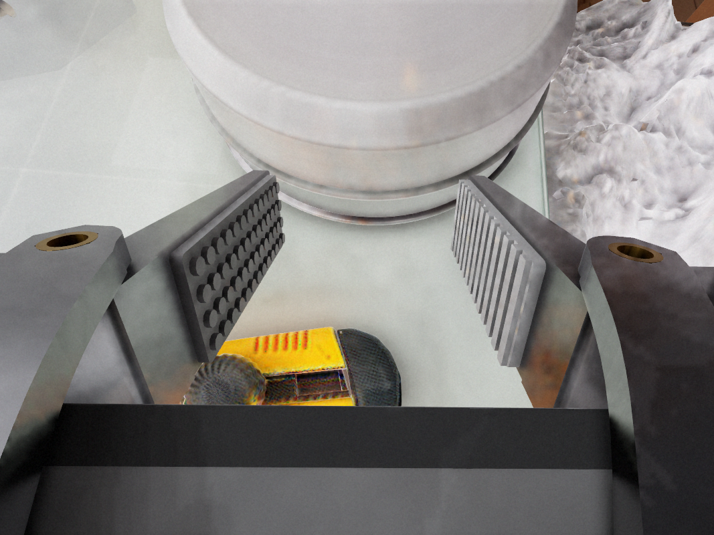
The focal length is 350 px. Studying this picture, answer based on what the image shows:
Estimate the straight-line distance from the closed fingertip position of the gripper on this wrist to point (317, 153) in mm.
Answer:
26

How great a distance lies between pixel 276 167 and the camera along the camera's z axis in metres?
0.13

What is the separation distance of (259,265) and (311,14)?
82 mm

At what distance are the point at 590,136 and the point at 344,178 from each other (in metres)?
0.15

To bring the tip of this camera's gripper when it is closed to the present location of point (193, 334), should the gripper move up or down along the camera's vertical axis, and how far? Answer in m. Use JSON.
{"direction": "down", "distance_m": 0.029}

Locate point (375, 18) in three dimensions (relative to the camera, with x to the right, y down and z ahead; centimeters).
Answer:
(0.6, -7.8, 10.9)

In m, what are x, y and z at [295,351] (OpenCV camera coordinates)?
(-0.021, 0.029, 0.125)

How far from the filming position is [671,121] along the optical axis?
187 mm

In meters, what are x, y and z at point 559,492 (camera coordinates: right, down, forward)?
(0.013, 0.014, 0.021)

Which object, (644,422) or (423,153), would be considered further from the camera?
(423,153)

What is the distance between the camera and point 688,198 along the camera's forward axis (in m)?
0.19

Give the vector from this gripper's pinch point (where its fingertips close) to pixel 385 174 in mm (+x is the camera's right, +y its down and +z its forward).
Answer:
(6, -15, 13)

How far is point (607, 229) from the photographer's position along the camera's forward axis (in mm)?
201

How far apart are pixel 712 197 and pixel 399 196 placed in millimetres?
177

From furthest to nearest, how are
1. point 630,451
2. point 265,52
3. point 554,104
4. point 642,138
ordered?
point 554,104 > point 642,138 > point 265,52 > point 630,451

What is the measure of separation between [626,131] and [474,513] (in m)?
0.23

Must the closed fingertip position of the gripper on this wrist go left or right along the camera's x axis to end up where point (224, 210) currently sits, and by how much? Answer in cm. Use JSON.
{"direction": "left", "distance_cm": 3.1}

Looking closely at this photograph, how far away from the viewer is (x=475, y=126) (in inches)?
4.19

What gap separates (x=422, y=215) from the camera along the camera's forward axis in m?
0.15

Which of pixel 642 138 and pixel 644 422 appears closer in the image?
pixel 644 422

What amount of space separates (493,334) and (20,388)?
6.4cm

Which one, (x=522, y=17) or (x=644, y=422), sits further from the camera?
(x=522, y=17)

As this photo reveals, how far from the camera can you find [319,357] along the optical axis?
0.12m

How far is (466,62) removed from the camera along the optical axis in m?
0.10

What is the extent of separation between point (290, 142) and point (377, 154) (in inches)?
1.10

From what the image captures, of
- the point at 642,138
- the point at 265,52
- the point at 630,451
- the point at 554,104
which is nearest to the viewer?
the point at 630,451

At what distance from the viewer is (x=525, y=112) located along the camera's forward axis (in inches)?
4.68
